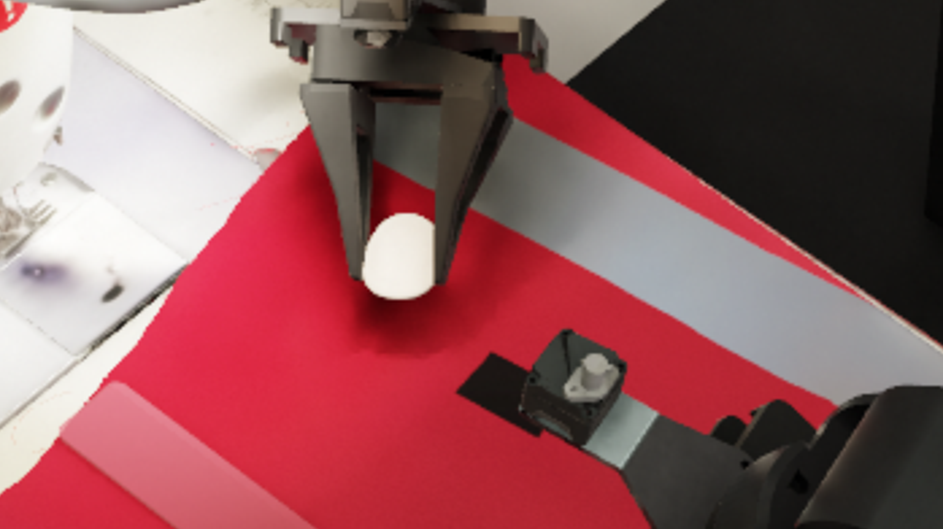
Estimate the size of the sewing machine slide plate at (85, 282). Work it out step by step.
Real span ~ 6.2 cm
Opposite edges: (30, 323), (143, 229)
Span in the image = sqrt((143 - 30)**2 + (323 - 229)**2) = 147 px
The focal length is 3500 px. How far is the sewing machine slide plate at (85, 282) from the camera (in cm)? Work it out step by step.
Depth = focal length * real span / span in the image = 3500 * 6.2 / 147 = 147.6 cm
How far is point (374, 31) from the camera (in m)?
1.280
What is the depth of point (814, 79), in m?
2.152
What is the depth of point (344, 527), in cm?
134.8
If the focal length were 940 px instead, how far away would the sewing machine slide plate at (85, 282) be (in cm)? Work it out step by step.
Depth = focal length * real span / span in the image = 940 * 6.2 / 147 = 39.6 cm
